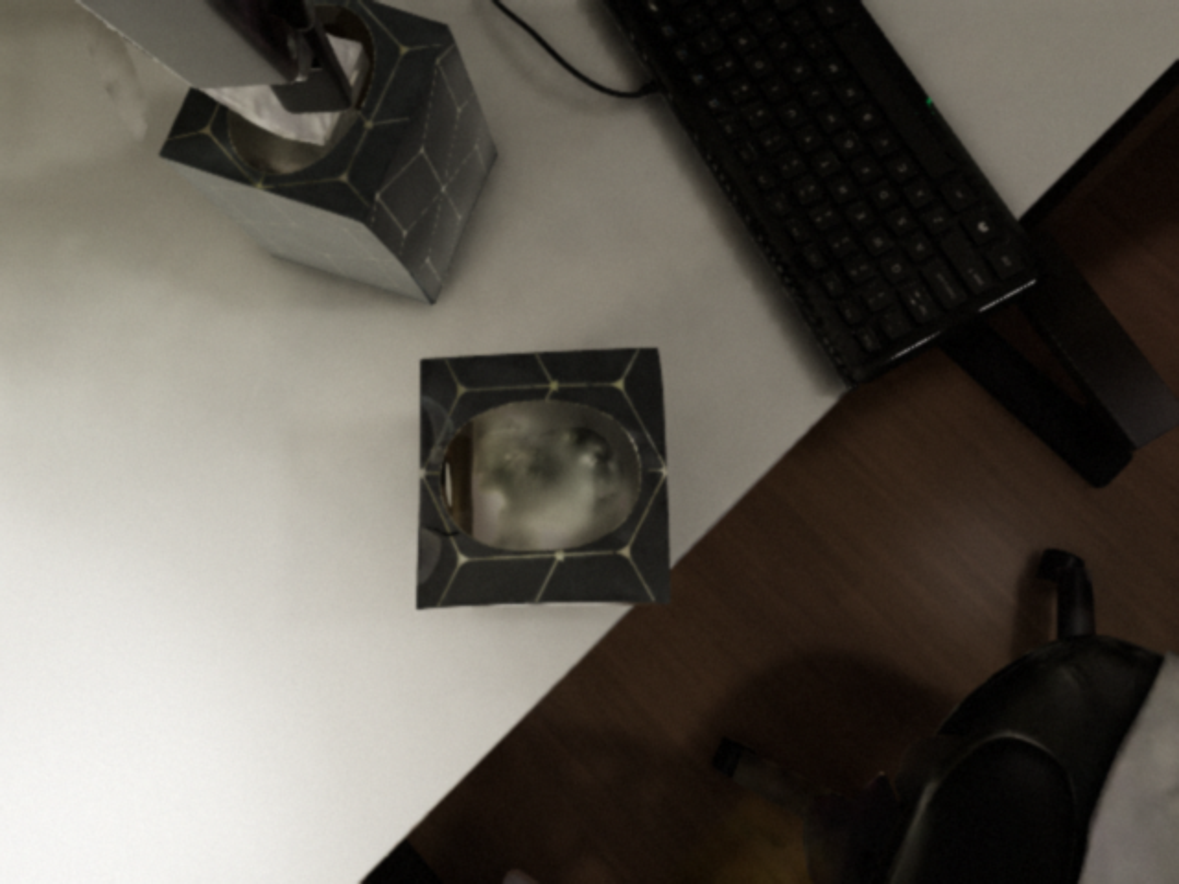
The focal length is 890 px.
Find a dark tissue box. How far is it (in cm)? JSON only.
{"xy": [594, 500], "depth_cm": 41.2}
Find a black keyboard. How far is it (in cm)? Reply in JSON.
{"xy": [783, 93], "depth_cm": 53.2}
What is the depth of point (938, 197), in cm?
52.0
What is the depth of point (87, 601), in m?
0.53
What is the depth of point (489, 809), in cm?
120.0
